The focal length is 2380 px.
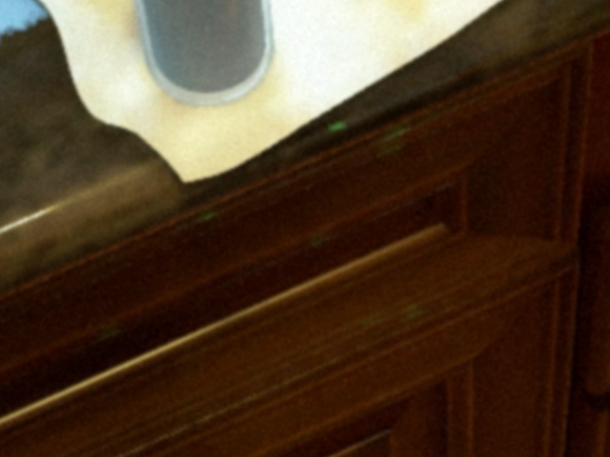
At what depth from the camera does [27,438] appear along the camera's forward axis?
893 millimetres

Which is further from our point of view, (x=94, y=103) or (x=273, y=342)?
(x=273, y=342)

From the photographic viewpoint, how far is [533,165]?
2.944 ft

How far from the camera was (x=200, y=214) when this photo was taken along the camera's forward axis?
2.675ft

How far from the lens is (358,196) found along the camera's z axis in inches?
33.61

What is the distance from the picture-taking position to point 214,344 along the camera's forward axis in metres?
0.901

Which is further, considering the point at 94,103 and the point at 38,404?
the point at 38,404

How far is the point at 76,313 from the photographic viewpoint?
2.734ft

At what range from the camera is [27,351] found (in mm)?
839

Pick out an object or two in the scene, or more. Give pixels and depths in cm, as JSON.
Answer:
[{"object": "spice jar", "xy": [231, 18], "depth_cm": 73.0}]

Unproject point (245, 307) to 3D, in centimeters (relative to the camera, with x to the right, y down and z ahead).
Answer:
(-2.3, 3.0, 89.7)

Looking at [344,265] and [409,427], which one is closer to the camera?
[344,265]

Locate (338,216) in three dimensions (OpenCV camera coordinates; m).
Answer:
(0.012, -0.004, 0.860)

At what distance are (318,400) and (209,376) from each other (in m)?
0.076

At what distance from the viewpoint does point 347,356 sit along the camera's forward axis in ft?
3.157

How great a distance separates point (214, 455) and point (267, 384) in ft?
0.140

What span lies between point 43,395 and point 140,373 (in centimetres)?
3.7

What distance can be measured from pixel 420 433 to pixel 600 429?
0.374 ft
